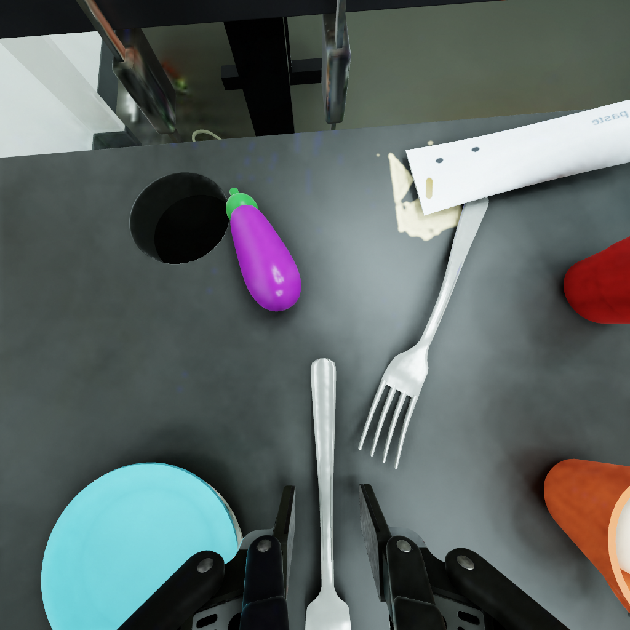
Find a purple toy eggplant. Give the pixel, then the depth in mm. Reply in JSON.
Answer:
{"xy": [271, 275], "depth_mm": 118}

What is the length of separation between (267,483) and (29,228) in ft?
0.795

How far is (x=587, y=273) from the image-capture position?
0.135 meters

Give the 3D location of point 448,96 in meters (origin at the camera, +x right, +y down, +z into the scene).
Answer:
(0.637, -1.043, 1.062)

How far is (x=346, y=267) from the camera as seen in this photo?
15.4 centimetres

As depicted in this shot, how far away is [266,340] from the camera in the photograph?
0.146 metres

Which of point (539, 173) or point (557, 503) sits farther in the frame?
point (539, 173)

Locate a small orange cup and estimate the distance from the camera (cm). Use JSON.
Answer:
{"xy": [587, 502], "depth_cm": 10.2}

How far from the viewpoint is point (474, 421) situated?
0.137 m

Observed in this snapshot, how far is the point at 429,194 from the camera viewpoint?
0.507ft

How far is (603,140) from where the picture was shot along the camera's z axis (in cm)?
13.6

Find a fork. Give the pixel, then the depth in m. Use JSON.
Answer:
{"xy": [320, 619], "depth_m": 0.119}

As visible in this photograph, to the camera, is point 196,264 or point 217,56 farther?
point 217,56

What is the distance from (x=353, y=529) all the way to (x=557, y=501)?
0.109 m

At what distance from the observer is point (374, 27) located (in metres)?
1.132

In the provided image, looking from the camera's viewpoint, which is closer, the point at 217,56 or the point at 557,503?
the point at 557,503

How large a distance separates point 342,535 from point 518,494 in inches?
4.19

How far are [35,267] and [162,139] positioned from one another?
129.1 centimetres

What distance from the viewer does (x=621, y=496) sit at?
3.66 inches

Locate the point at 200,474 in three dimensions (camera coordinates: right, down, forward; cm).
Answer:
(-6.9, 9.6, 13.4)
